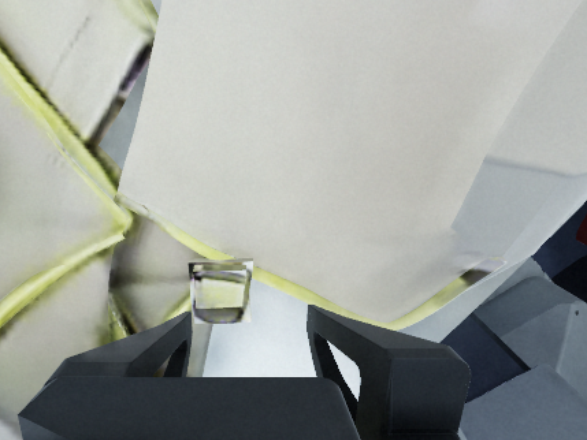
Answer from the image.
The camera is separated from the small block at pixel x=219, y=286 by 0.20 metres.
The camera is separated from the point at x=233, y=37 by 0.16 metres.
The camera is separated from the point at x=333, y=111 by 0.16 metres.
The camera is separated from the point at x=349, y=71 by 0.16 metres.
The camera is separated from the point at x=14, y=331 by 0.12 metres.
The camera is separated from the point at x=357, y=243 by 0.18 metres.
